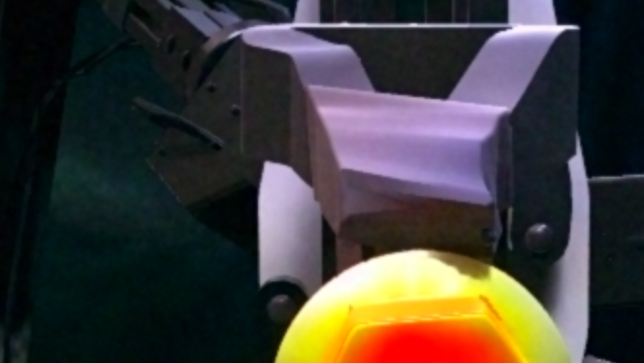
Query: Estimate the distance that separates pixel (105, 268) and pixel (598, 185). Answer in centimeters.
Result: It's about 63.0 cm.
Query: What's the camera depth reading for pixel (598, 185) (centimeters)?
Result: About 25.6 cm.
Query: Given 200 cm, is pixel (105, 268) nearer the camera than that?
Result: yes
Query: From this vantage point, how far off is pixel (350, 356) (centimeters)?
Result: That's 12.1 cm.
